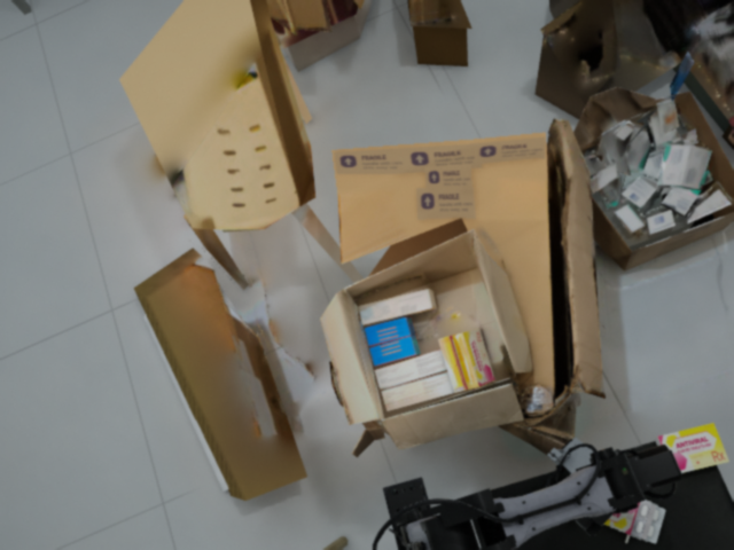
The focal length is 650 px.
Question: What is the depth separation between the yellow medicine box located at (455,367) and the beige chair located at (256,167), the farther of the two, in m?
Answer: 0.32

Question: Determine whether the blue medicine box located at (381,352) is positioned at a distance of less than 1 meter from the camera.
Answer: no

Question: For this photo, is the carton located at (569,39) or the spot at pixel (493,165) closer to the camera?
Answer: spot at pixel (493,165)

